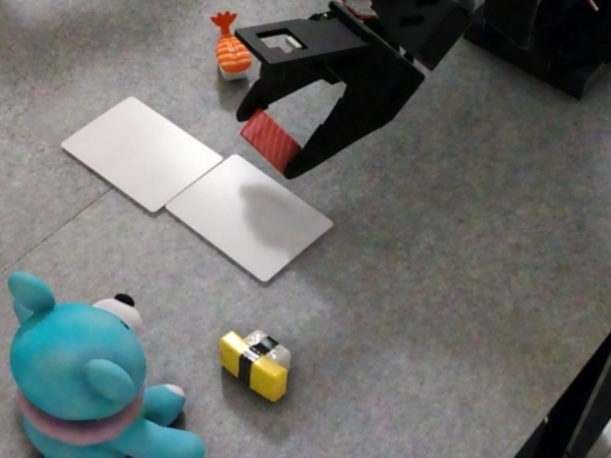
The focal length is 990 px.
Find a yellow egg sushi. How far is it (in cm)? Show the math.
Location: (268, 376)
Edge pixels: (223, 336), (286, 381)
Size in pixels = sqrt((286 - 223)^2 + (381 - 336)^2) = 77 px
Physical size ≈ 4.3 cm
Depth = focal length * physical size / size in pixels = 990 * 4.3 / 77 = 55.3 cm
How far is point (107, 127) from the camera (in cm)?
64.9
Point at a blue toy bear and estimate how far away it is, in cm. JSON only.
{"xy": [65, 354], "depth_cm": 45.0}
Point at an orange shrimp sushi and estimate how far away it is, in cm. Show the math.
Location: (236, 62)
Edge pixels: (218, 12), (240, 78)
Size in pixels = sqrt((240 - 218)^2 + (78 - 12)^2) = 70 px
Physical size ≈ 4.6 cm
Depth = focal length * physical size / size in pixels = 990 * 4.6 / 70 = 65.1 cm
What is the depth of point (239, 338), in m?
0.538
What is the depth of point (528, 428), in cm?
54.0
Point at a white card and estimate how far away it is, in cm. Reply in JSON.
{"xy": [268, 216], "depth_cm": 61.3}
